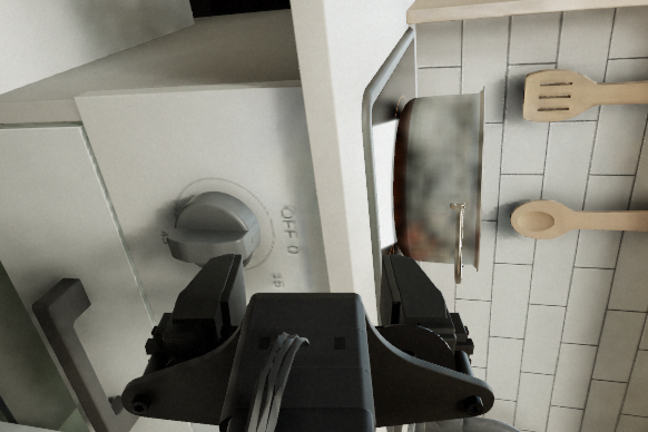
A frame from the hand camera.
For a straight-on approach to the wooden slotted spatula at (x=566, y=107), shift the end effector 19.6 centimetres to the right and 0.3 centimetres up.
Aligning the claw with point (x=600, y=280) in the end effector's frame takes 27.5 centimetres to the right and 17.0 centimetres down.
Out of the wooden spoon at (x=536, y=216) and the silver pot at (x=452, y=145), the TCP is closer to the silver pot.
Along the tool axis, the wooden slotted spatula at (x=566, y=107) sits beyond the tool tip by 24.3 centimetres.
Relative to the fingertips, the closer of point (x=488, y=145) and point (x=66, y=192) is point (x=66, y=192).
